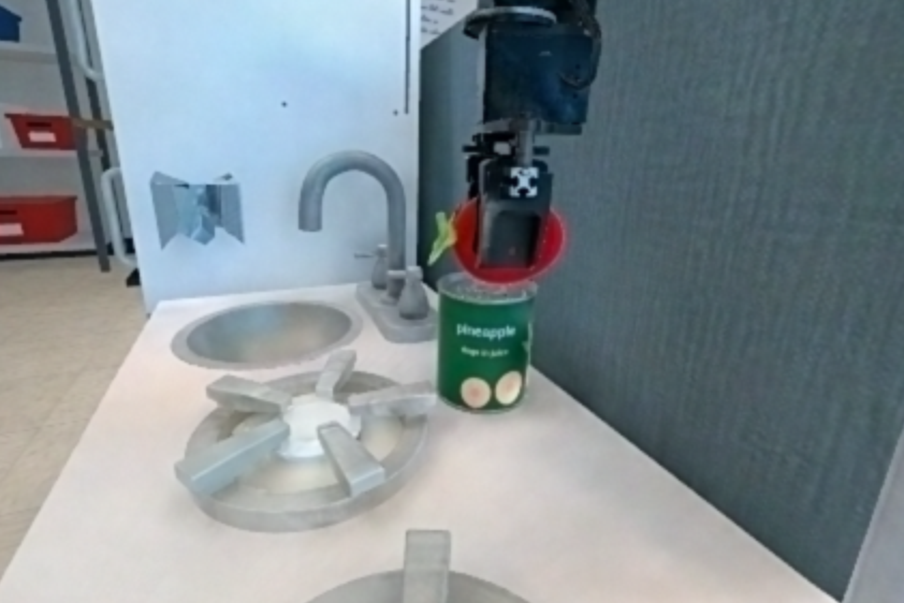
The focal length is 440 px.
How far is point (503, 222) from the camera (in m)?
0.195
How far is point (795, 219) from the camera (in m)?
0.183
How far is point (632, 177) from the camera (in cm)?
26.3
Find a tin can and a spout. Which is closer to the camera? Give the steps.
Tin can: pixel (479, 310), depth: about 26.8 cm
Spout: pixel (305, 207), depth: about 38.3 cm
Depths: 26.8 < 38.3
Answer: tin can
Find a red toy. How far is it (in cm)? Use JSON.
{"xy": [456, 230], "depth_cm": 21.5}
